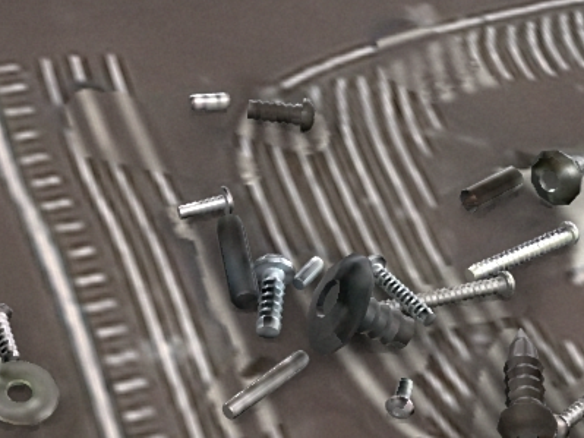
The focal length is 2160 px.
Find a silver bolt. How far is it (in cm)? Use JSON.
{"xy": [271, 268], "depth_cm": 28.3}
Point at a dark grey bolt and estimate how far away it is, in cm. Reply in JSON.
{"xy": [337, 290], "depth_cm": 27.7}
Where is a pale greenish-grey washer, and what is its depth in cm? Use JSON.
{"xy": [35, 410], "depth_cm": 26.4}
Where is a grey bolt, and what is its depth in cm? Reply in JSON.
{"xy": [499, 284], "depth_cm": 28.8}
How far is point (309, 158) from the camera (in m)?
0.31
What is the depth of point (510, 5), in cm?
33.7
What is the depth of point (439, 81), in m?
0.32
